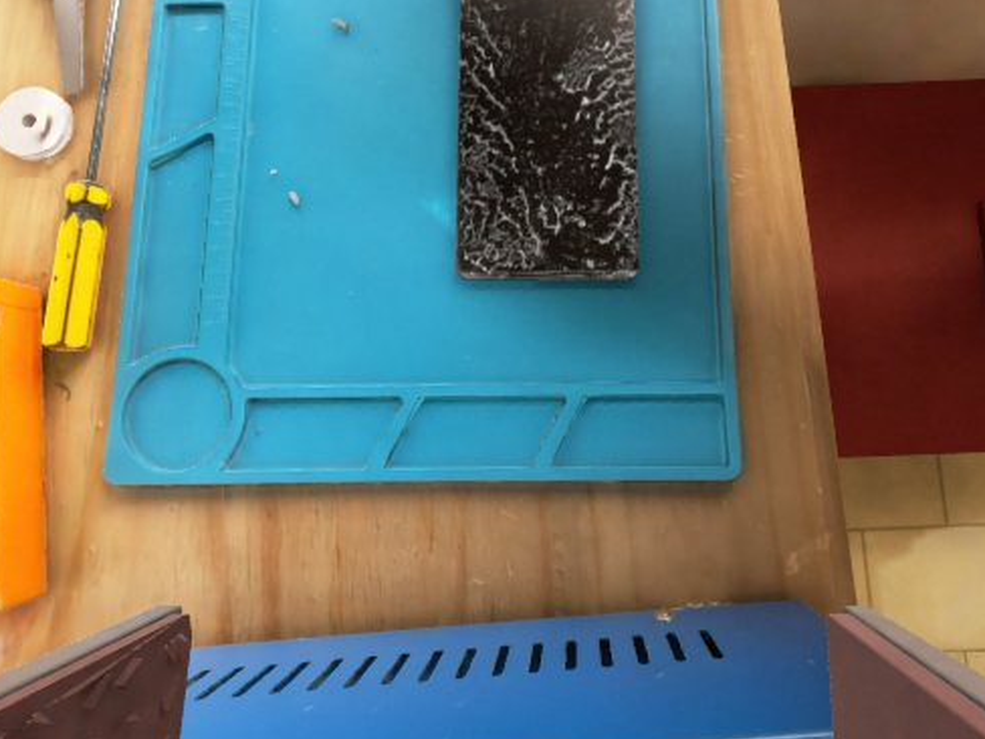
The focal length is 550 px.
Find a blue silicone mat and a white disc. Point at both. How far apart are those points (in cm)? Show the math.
Blue silicone mat: at (239, 41), depth ≈ 23.2 cm
White disc: at (23, 116), depth ≈ 22.8 cm
Offset in the image plane ≈ 9.3 cm
Depth offset = 23.2 − 22.8 = 0.4 cm
Distance = √(offset in the image plane² + depth offset²) = √(9.3² + 0.4²) = 9.3 cm
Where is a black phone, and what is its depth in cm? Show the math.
Pixel: (564, 156)
Edges: (458, 95), (635, 92)
Apparent size = √((635 − 458)² + (95 − 92)²) = 177 px
Physical size ≈ 7.3 cm
Depth = focal length × physical size / apparent size = 550 × 7.3 / 177 = 22.7 cm
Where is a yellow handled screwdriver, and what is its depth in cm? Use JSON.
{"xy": [61, 324], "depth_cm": 20.8}
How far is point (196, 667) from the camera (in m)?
0.176
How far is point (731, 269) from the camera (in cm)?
22.2
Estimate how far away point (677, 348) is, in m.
0.215
